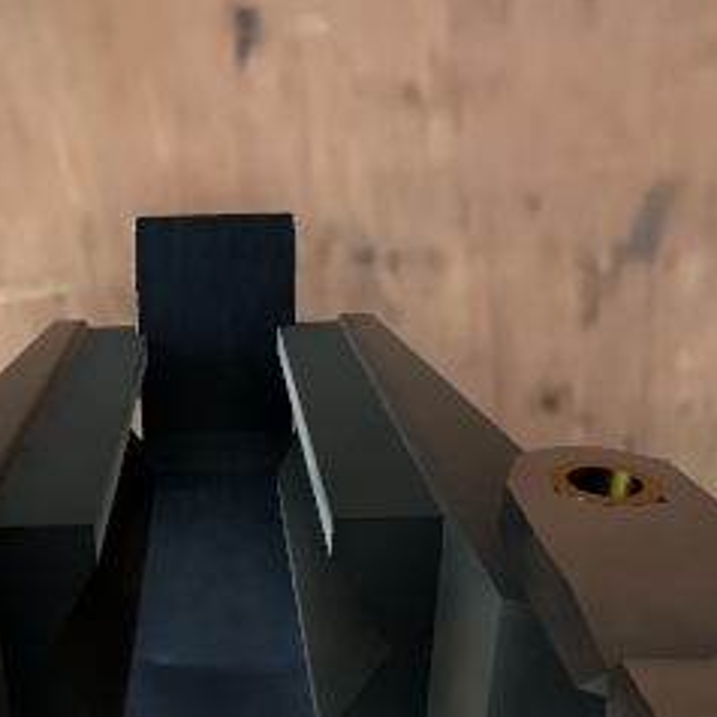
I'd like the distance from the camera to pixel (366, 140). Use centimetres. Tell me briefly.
The distance from the camera to pixel (366, 140) is 12.0 cm.

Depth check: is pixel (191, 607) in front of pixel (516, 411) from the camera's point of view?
yes

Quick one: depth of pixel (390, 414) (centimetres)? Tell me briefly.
Pixel (390, 414) has a depth from the camera of 7.6 cm.

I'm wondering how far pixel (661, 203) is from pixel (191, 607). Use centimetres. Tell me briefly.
Between pixel (191, 607) and pixel (661, 203), the distance is 8.5 cm.

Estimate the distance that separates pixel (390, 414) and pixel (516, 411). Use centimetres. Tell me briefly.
The real-world distance between pixel (390, 414) and pixel (516, 411) is approximately 6.2 cm.

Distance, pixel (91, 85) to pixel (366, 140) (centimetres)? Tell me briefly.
Going straight from pixel (91, 85) to pixel (366, 140) covers 3.6 cm.

